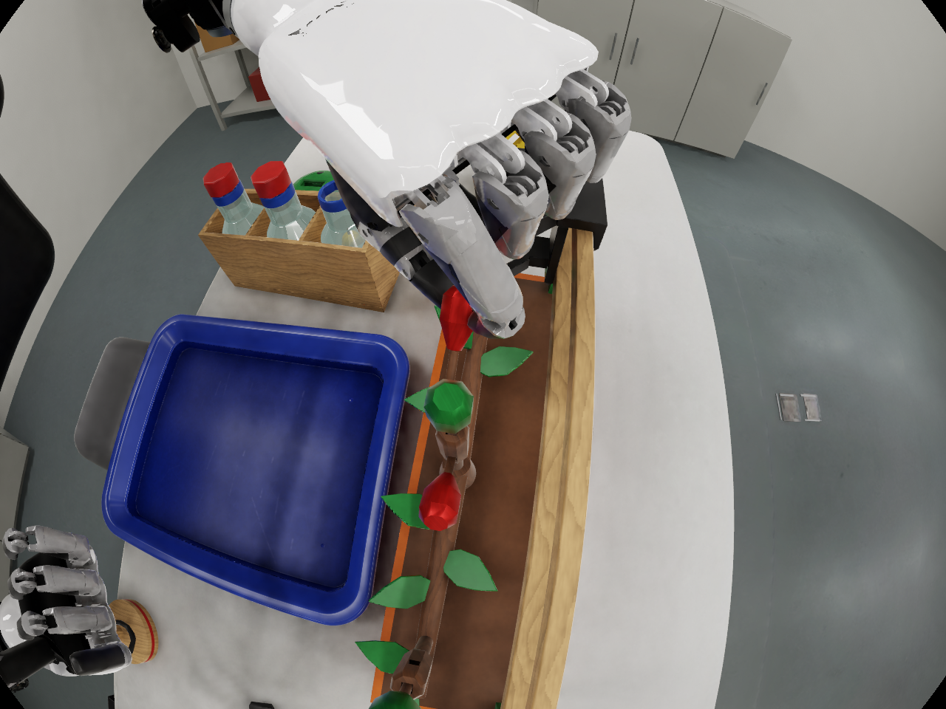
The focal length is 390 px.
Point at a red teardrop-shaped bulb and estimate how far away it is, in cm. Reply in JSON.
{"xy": [445, 507], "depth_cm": 13.8}
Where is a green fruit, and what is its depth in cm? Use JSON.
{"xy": [448, 402], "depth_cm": 11.9}
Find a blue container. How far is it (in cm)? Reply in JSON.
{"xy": [273, 431], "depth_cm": 29.8}
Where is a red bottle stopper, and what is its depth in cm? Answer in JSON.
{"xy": [226, 176], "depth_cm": 25.9}
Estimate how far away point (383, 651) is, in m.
0.17
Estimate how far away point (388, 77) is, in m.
0.08
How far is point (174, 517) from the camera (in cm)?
25.7
